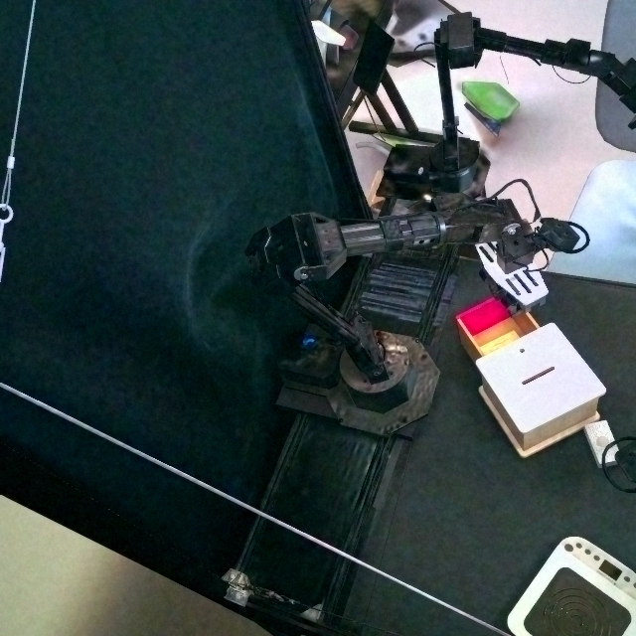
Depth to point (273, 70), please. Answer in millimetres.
It's roughly 993 millimetres from the lens.
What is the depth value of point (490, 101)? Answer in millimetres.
Looks like 2640 millimetres.
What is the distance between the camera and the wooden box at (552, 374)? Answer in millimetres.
Close to 1101 millimetres.
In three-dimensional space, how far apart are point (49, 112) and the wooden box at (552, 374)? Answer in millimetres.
Estimated: 829 millimetres.
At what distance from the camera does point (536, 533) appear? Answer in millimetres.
Around 1084 millimetres.
